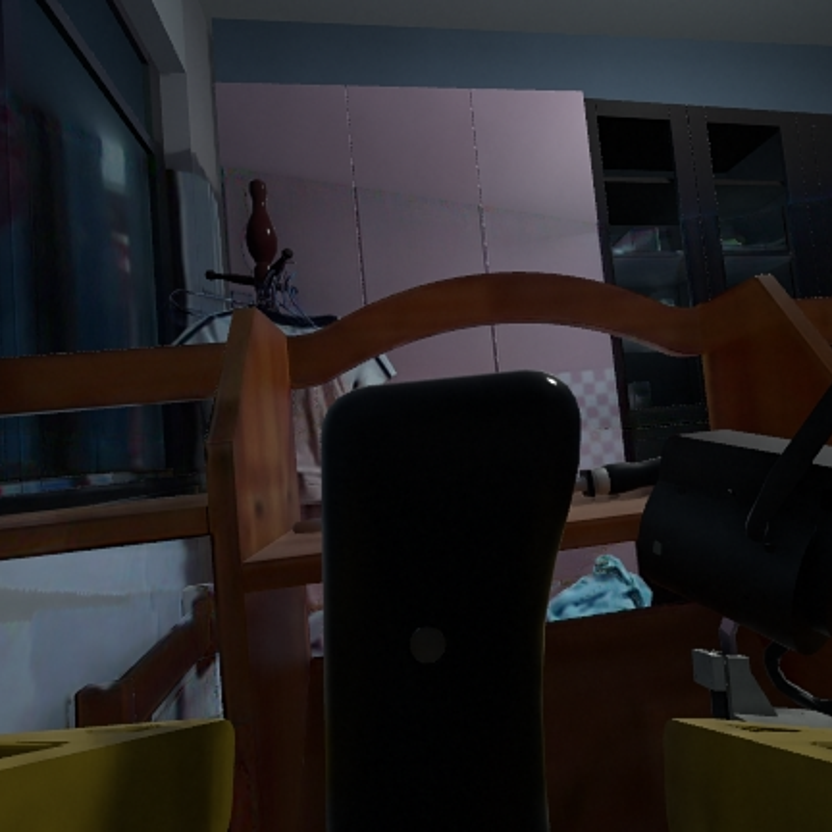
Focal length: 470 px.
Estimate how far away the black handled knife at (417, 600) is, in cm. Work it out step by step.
Physical size ~ 2.6 cm
Edge pixels: (324, 600), (548, 600)
Apparent size = 548 - 324 = 224 px
Depth = focal length * physical size / apparent size = 470 * 2.6 / 224 = 5.5 cm
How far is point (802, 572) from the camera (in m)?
0.151
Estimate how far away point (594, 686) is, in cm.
33.8
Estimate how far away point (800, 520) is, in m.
0.155
